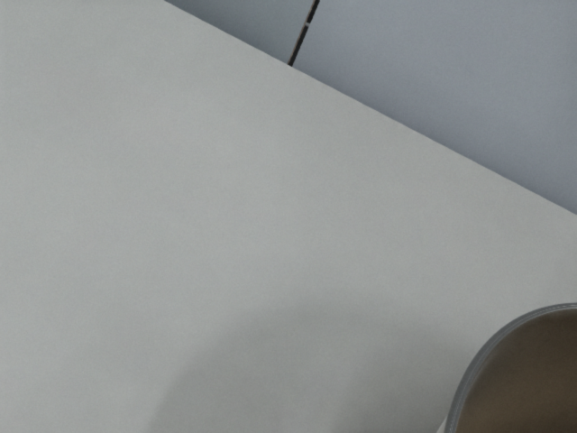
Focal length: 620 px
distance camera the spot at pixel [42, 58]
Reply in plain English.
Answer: From the lens, the spot at pixel [42, 58] is about 14.6 in away.
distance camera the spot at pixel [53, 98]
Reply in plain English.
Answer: From the lens, the spot at pixel [53, 98] is about 13.9 in away.
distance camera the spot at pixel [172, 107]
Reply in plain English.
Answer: From the lens, the spot at pixel [172, 107] is about 15.1 in away.
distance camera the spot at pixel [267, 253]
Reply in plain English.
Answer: From the lens, the spot at pixel [267, 253] is about 13.2 in away.
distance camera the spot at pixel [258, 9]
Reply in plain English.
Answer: From the lens, the spot at pixel [258, 9] is about 17.8 in away.
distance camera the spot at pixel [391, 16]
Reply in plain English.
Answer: From the lens, the spot at pixel [391, 16] is about 16.7 in away.
